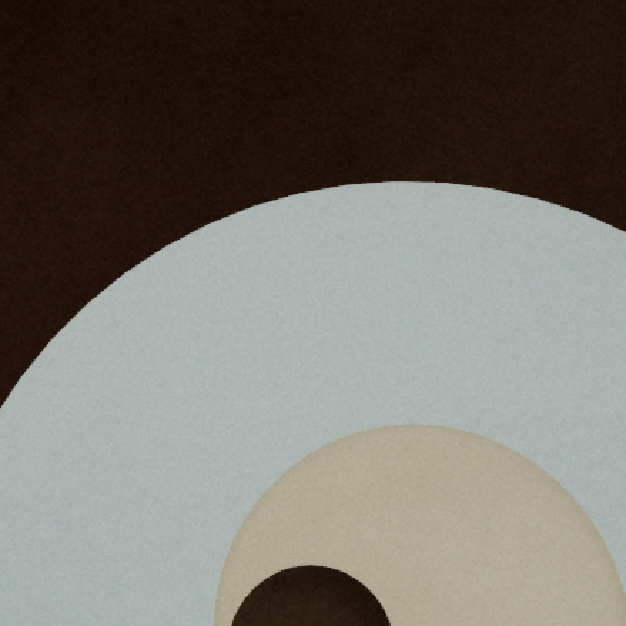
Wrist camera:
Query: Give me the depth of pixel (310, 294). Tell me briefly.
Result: The camera depth at pixel (310, 294) is 0.107 m.
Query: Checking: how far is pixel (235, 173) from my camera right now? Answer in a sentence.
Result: In this image, the depth of pixel (235, 173) is roughly 0.283 m.
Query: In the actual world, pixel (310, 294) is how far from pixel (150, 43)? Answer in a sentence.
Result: The segment joining pixel (310, 294) and pixel (150, 43) has a length of 0.212 m.
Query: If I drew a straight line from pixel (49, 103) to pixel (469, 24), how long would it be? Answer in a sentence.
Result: In the real scene, pixel (49, 103) and pixel (469, 24) are separated by 0.127 m, point to point.
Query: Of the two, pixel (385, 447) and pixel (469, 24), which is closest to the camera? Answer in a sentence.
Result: Of pixel (385, 447) and pixel (469, 24), the lower depth value goes to pixel (385, 447).
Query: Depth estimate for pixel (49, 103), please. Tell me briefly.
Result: The distance between the lens and pixel (49, 103) is 0.291 m.
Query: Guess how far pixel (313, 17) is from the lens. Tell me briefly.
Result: The camera is separated from pixel (313, 17) by 0.301 m.
